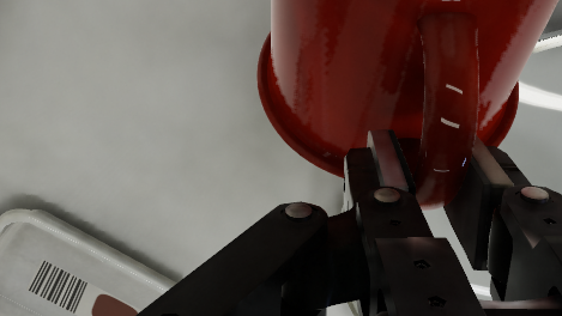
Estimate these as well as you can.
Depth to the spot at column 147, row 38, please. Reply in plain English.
The image puts the spot at column 147, row 38 at a depth of 281 millimeters.
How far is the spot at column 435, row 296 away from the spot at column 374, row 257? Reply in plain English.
Taking depth into account, the spot at column 435, row 296 and the spot at column 374, row 257 are 17 millimeters apart.
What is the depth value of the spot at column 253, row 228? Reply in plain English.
From where the picture was taken, the spot at column 253, row 228 is about 116 millimeters away.
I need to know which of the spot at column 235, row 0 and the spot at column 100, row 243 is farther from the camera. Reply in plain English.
Between the spot at column 235, row 0 and the spot at column 100, row 243, the object deeper in the scene is the spot at column 100, row 243.
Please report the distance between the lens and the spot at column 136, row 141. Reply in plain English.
From the lens, the spot at column 136, row 141 is about 311 millimeters away.
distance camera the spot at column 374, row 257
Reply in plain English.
In this image, the depth of the spot at column 374, row 257 is roughly 103 millimeters.
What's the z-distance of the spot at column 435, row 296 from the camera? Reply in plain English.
The z-distance from the camera to the spot at column 435, row 296 is 88 millimeters.
